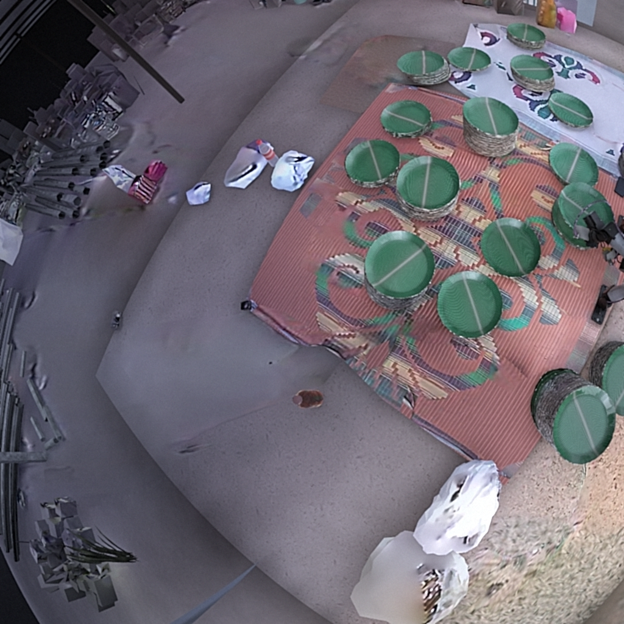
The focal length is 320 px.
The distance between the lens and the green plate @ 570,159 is 4.2 feet.
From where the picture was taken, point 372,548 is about 4.2 feet away.
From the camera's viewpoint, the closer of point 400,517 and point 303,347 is point 400,517.
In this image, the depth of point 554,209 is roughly 4.2 feet.
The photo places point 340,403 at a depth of 5.0 feet.
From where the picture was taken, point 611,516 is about 2.8 feet away.
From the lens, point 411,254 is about 4.6 feet away.
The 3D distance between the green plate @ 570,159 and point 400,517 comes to 6.9 feet.
